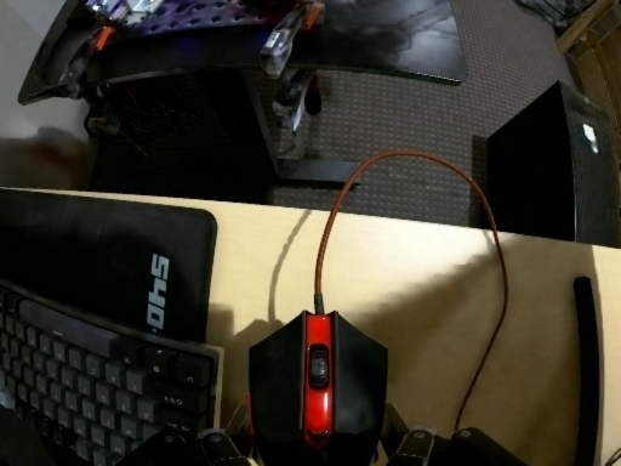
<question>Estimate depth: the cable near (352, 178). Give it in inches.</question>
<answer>Maybe 6.5 inches.</answer>
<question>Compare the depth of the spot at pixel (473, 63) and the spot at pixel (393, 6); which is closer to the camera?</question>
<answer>The spot at pixel (393, 6) is nearer.</answer>
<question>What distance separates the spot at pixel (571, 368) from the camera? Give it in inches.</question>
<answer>Roughly 7.8 inches.</answer>
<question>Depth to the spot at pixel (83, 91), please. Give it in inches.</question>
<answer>About 10.2 inches.</answer>
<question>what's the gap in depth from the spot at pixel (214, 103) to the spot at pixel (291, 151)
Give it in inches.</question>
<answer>The gap is 20.9 inches.</answer>
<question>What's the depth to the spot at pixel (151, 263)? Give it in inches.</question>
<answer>It's about 8.2 inches away.</answer>
